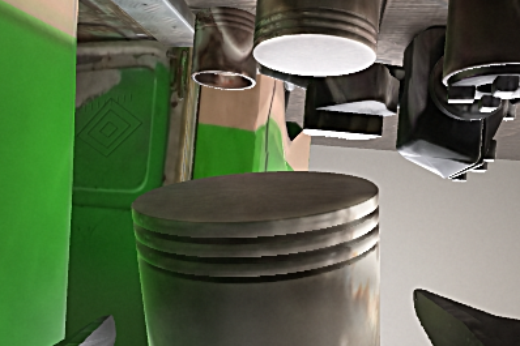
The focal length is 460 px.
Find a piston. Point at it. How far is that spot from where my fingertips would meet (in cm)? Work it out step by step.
Where the fingertips would meet: at (261, 302), depth: about 14.2 cm
Piston: at (269, 302), depth: about 11.5 cm
Ahead = object depth - fingertip depth = 11.5 - 14.2 = -2.7 cm
Right of the fingertips: about 0.1 cm
Down from the fingertips: about -0.6 cm
Distance = sqrt(ahead^2 + right^2 + down^2) = sqrt((-2.7)^2 + 0.1^2 + (-0.6)^2) = 2.8 cm
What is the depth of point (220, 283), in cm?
11.6
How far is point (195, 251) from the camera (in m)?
0.12
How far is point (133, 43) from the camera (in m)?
0.85
